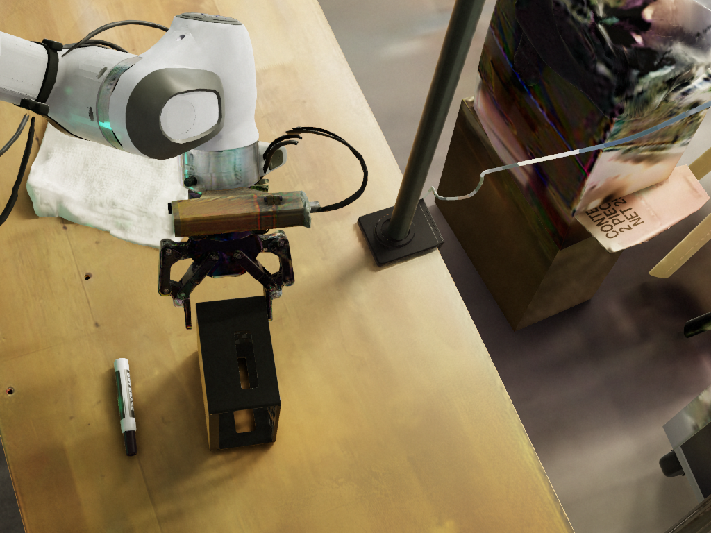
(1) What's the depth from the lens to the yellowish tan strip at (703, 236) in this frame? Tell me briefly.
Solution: Roughly 2.21 m.
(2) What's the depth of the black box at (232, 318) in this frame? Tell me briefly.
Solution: Roughly 1.18 m.
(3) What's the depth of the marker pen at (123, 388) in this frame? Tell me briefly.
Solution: Roughly 1.25 m.
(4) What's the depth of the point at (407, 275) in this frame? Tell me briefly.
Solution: Roughly 1.38 m.
